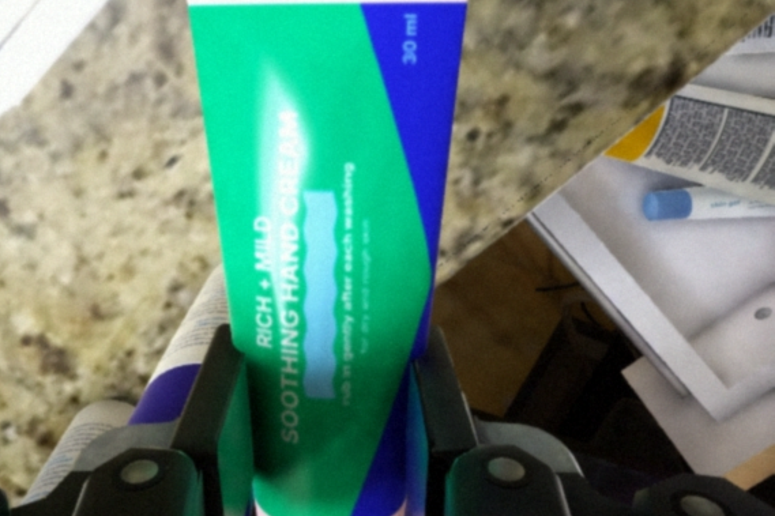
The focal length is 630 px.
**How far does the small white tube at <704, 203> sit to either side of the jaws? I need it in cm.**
Maybe 21 centimetres right.

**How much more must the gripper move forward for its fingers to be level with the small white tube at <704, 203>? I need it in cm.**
I'd say 24 centimetres.

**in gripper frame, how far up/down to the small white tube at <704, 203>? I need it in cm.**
You'd move 3 centimetres down.

